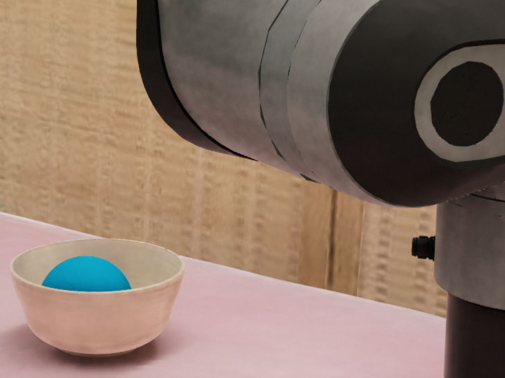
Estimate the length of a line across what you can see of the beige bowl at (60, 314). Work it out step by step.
Real size: about 10.2 cm
Opposite edges: (17, 297), (175, 297)
Size in pixels = 175 - 17 = 158 px
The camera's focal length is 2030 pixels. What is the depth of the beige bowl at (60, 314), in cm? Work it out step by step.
Distance = focal length * real size / size in pixels = 2030 * 10.2 / 158 = 131.1 cm
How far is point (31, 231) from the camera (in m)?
1.610
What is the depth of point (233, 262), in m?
1.883
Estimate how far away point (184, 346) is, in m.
1.355
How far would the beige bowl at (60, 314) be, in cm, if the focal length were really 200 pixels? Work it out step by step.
Distance = focal length * real size / size in pixels = 200 * 10.2 / 158 = 12.9 cm
